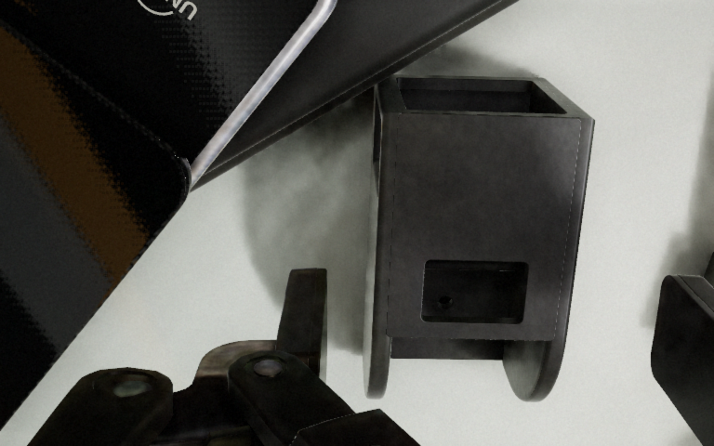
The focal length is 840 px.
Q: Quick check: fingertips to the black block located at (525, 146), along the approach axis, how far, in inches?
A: 0.5 inches.
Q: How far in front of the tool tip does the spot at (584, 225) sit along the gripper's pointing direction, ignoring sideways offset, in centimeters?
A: 6.0 centimeters.
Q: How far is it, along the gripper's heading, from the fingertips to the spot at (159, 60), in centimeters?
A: 2.2 centimeters.
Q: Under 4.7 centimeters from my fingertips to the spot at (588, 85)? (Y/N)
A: N.
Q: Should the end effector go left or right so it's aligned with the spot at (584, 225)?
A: Right.
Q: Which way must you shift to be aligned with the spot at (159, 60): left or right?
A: Left.
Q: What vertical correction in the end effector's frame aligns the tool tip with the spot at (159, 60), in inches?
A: 1.8 inches up.
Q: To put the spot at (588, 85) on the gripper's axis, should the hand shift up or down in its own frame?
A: Up.
